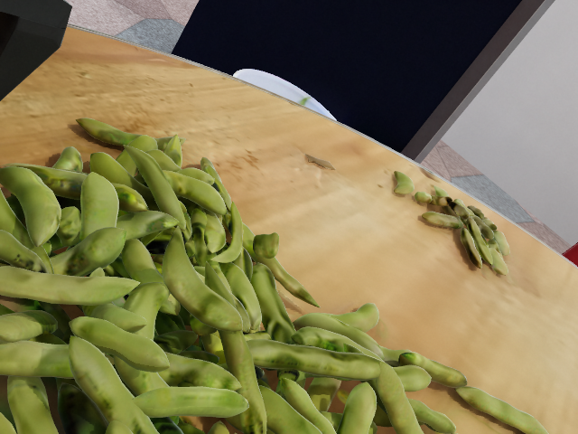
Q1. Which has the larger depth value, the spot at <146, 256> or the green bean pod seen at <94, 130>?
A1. The green bean pod seen at <94, 130>.

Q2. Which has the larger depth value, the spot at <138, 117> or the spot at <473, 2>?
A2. The spot at <473, 2>.

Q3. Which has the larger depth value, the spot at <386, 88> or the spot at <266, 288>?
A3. The spot at <386, 88>.

